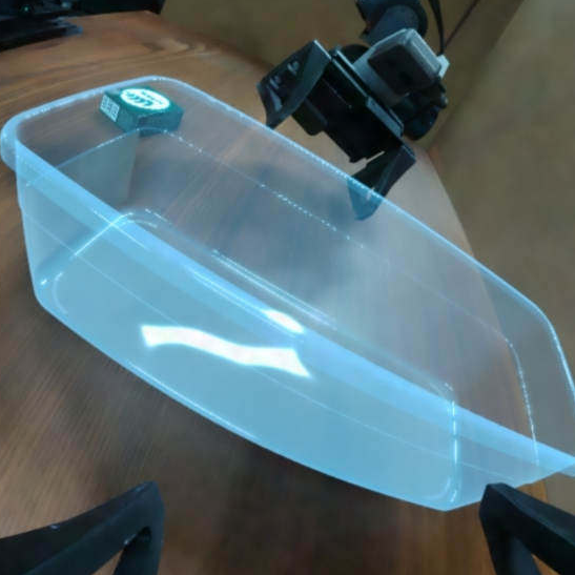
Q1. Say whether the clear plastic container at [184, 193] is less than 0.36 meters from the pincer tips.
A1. yes

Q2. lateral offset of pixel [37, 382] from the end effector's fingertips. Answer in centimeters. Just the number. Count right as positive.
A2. -13.5

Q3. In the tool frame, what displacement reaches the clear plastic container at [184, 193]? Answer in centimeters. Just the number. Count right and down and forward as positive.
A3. [-9.3, -8.8, 16.5]

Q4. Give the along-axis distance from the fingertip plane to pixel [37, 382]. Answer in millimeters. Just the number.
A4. 46

